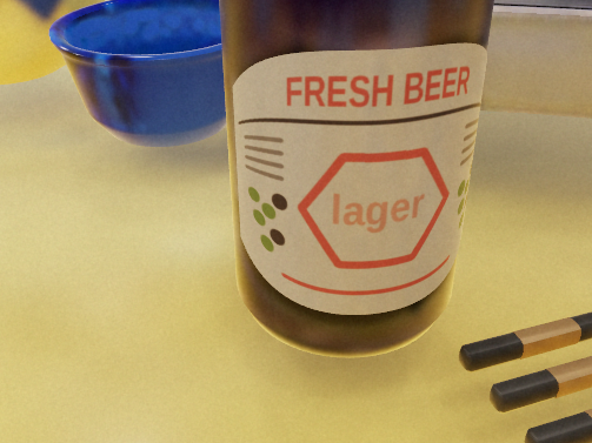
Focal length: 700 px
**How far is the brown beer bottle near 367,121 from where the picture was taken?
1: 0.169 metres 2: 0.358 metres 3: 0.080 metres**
1

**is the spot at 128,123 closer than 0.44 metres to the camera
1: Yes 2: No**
1

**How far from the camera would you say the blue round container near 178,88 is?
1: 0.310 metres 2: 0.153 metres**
1

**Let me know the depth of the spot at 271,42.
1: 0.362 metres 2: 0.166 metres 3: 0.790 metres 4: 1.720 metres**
2

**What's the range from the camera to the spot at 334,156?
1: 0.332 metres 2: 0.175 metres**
2

